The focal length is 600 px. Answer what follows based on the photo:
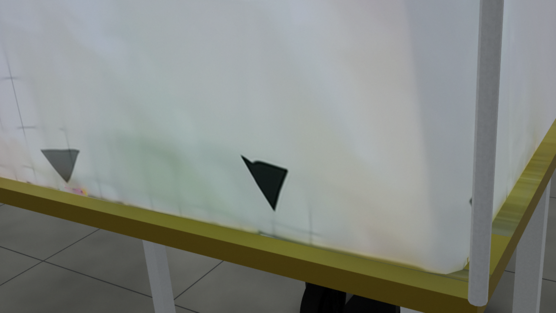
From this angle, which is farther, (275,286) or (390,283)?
(275,286)

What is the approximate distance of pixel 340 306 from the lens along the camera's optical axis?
159.7 cm

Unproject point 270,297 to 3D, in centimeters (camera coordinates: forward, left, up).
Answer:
(184.3, 2.2, -42.8)

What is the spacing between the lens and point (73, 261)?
214.1cm

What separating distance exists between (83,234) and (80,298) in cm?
45.6

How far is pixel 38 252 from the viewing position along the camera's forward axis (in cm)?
222.5

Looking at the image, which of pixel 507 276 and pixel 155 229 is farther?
pixel 507 276

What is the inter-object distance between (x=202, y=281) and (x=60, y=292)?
0.460m

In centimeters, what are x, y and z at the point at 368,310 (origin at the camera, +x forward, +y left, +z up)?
(172.9, -25.8, -43.9)

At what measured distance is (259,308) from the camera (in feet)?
5.879

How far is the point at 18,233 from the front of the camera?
7.835ft

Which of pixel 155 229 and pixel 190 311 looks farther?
pixel 190 311

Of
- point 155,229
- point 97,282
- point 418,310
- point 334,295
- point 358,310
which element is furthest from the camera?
point 97,282

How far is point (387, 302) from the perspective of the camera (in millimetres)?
559

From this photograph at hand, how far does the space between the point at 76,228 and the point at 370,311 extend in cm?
126.3

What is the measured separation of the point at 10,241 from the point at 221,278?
0.924 meters

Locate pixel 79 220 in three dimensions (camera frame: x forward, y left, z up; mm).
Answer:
(768, 252, -81)

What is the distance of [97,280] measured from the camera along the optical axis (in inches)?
79.13

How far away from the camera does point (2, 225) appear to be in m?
2.467

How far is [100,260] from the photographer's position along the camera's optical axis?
2135 mm

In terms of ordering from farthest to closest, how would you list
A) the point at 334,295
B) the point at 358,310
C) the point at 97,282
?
the point at 97,282, the point at 358,310, the point at 334,295

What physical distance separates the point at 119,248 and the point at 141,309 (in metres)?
0.432

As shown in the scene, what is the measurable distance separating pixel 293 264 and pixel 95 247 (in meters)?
1.784
